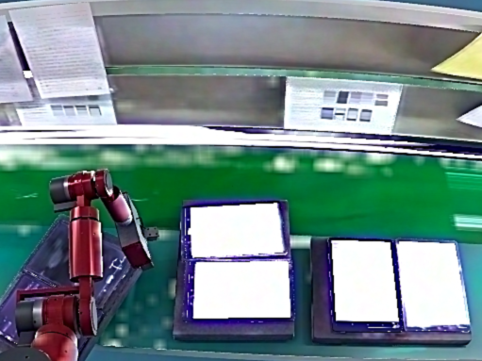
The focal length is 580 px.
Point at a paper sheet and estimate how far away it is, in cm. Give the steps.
Position in the image: (322, 104)
Edges: (284, 102), (397, 108)
Apparent span = sqrt((397 - 284)^2 + (108 - 102)^2) = 113 px
Actual span: about 30.3 cm
Depth = focal length * actual span / apparent span = 580 * 30.3 / 113 = 155.5 cm
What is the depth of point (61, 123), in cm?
160.2
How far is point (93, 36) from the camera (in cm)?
132.0
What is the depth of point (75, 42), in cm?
133.8
